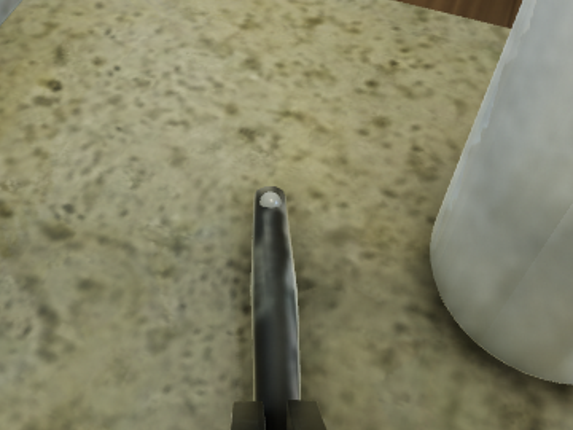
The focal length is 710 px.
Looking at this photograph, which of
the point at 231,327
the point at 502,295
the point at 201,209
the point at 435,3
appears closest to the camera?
the point at 502,295

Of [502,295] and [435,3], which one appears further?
[435,3]

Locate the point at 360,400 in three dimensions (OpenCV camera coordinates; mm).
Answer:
(20, 50, 193)

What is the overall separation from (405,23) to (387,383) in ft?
0.48

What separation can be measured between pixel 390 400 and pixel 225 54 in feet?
0.46

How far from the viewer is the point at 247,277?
0.21 meters

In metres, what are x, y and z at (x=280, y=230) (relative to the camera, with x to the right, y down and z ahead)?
(-0.002, 0.004, 0.190)

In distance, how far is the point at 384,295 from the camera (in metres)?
0.21

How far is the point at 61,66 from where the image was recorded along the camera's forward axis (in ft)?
0.84

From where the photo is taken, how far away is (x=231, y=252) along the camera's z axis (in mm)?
217

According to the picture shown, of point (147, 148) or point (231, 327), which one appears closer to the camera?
point (231, 327)

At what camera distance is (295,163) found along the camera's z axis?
23.6 centimetres

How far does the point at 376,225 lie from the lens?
0.734 ft

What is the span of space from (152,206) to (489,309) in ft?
0.35

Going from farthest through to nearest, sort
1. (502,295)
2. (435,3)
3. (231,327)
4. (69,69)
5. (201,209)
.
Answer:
(435,3) > (69,69) > (201,209) > (231,327) > (502,295)

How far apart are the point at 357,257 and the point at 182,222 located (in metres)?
0.06

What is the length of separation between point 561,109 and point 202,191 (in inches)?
4.93

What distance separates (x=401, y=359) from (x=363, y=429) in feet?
0.07

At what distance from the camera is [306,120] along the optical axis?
0.809 feet

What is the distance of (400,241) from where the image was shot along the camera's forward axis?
22.1 cm

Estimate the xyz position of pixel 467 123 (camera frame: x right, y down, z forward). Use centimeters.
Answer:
(6.3, -3.2, 24.8)

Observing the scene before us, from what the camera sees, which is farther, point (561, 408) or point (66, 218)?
point (66, 218)

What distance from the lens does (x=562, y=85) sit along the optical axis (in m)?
0.13
